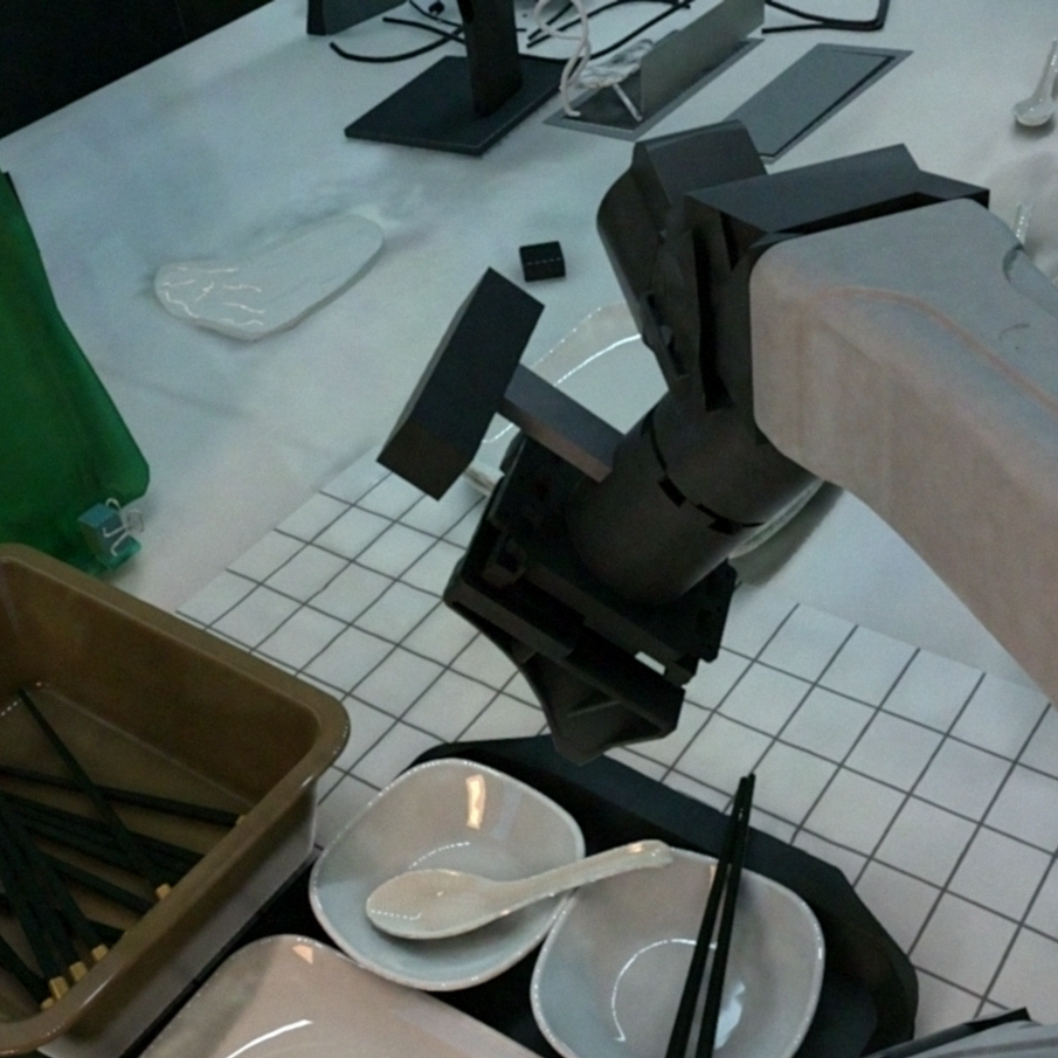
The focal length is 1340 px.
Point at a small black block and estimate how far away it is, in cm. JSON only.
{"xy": [537, 254], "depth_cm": 115.3}
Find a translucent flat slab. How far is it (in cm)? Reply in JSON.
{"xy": [316, 265], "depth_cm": 118.6}
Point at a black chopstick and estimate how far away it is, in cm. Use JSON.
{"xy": [710, 1028], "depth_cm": 58.9}
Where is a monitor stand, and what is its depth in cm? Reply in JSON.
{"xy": [430, 118], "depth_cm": 139.3}
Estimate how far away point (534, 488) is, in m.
0.50
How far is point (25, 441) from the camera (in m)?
0.86
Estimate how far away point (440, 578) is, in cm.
88.6
